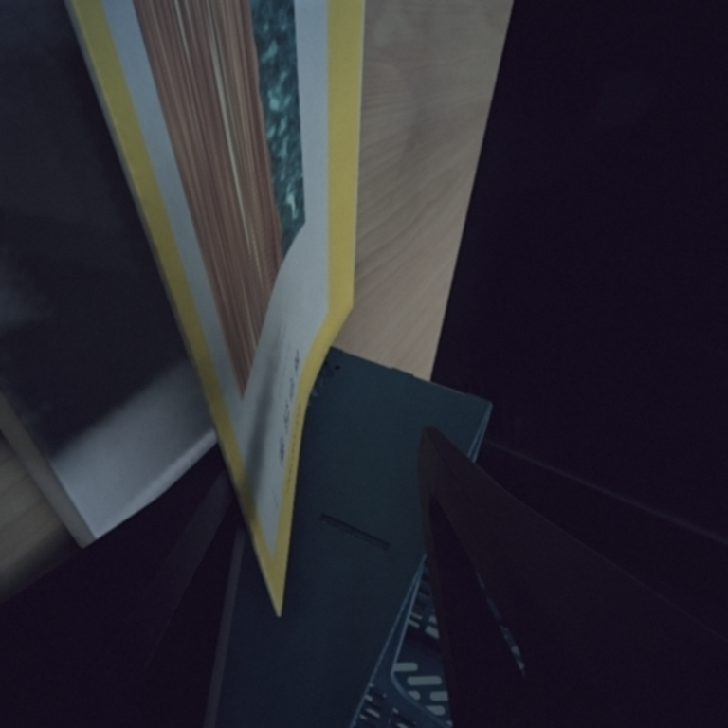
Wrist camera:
1. Where along the depth axis is the spot at pixel (404, 296), counting from the camera? A rough figure will do.
14 in.
2. The spot at pixel (654, 580) and the spot at pixel (212, 190): which is further from the camera?
The spot at pixel (654, 580).
3. Tell me if the spot at pixel (667, 120) is nearer to the camera than 90 in. Reply YES or NO.
YES.
4. How far into the scene is the spot at pixel (153, 434), counting from the camera? A rough figure will do.
5 in.
5. please estimate depth for the spot at pixel (295, 571)
A rough figure will do.
6 in.
